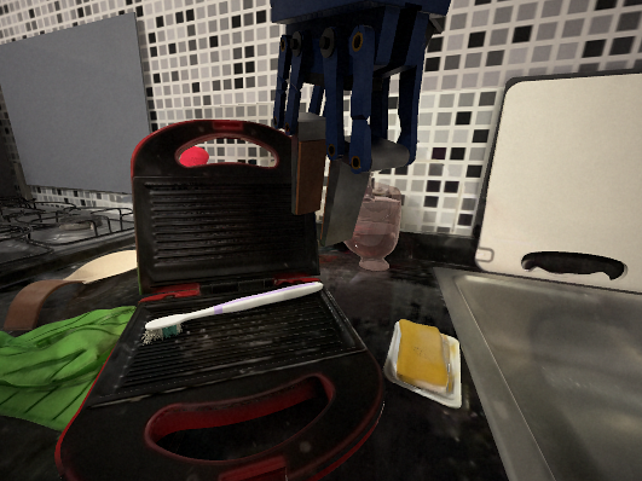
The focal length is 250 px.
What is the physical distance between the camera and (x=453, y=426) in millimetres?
222

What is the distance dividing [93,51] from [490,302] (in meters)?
1.16

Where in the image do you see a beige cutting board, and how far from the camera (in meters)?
(619, 203), 0.444 meters

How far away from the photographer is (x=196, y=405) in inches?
6.67

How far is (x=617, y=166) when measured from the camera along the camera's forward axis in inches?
16.97

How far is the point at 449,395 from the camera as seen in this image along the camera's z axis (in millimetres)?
244

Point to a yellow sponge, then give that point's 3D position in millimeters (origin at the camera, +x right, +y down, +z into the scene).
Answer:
[412,359], at (87, 116, 268)

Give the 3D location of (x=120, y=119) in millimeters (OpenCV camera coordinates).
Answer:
(-599, -360, 656)

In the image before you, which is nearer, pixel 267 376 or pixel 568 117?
pixel 267 376

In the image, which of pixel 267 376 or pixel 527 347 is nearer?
pixel 267 376

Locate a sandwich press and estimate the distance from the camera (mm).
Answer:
(305, 341), 239 mm

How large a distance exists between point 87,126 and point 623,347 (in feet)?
4.41

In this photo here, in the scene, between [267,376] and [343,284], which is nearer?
[267,376]

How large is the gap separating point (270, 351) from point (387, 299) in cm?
22.3

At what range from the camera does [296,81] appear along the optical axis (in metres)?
0.13

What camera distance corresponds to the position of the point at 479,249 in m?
0.51

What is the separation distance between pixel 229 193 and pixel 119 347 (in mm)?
183

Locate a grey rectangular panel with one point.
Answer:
(57, 139)

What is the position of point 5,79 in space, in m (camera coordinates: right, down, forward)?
(-1.113, -0.567, 0.728)

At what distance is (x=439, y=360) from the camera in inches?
10.59

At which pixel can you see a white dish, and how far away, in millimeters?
[452,399], 239 millimeters

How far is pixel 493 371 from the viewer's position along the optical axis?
27.7 centimetres
